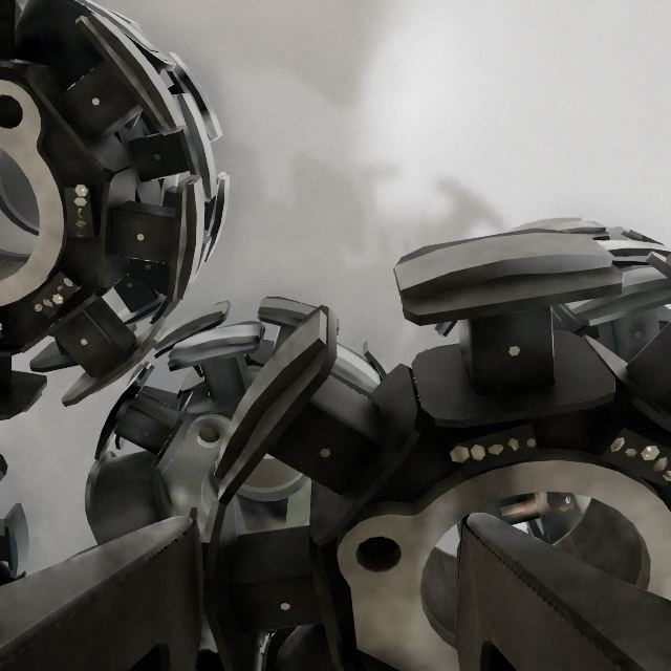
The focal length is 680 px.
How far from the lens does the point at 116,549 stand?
72mm

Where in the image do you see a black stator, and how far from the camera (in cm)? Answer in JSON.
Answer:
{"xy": [83, 158], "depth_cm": 12.4}

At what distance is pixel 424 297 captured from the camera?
0.241 ft

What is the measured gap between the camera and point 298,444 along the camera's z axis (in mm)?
80

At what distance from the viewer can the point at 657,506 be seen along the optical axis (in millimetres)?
81

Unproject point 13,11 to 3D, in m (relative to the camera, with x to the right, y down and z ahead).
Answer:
(-0.058, -0.059, 0.123)

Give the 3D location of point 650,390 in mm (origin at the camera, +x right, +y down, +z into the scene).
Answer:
(37, 7, 81)

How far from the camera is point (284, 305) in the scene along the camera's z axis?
190mm

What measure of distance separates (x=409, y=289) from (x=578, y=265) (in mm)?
18

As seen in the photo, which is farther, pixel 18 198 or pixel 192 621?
pixel 18 198

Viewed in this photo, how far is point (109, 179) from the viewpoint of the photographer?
123 millimetres

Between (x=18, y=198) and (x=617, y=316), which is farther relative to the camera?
(x=18, y=198)

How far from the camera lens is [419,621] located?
89 mm

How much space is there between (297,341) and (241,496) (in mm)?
127

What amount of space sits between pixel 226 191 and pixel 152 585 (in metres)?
0.13

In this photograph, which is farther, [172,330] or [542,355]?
[172,330]

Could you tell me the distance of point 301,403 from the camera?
0.234 ft

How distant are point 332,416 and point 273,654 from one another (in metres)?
0.05
